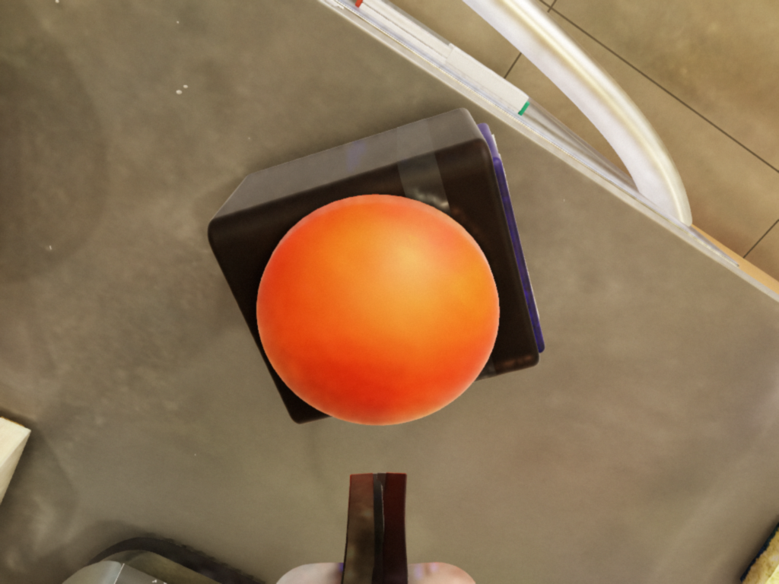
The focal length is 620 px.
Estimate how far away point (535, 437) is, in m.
0.355
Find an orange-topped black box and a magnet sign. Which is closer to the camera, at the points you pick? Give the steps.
Orange-topped black box: at (351, 248), depth ≈ 19.3 cm
Magnet sign: at (488, 80), depth ≈ 31.6 cm
Compare the depths: 19.3 < 31.6
Closer to the camera: orange-topped black box
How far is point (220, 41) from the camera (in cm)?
26.5
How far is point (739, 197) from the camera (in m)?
1.171
